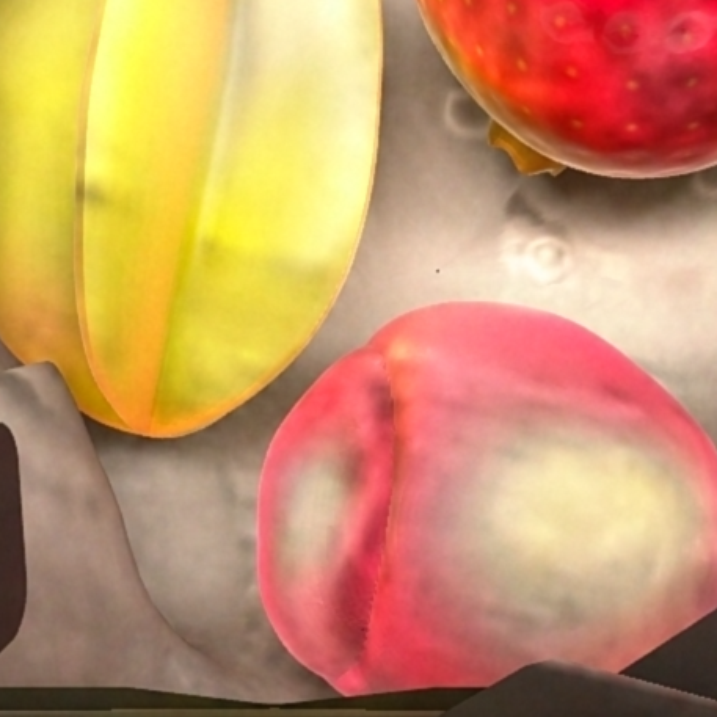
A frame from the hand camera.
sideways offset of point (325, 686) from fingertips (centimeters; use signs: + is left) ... +2.1
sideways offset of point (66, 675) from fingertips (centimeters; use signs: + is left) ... +4.8
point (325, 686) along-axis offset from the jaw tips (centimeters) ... 7.7
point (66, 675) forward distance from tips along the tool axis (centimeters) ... 3.3
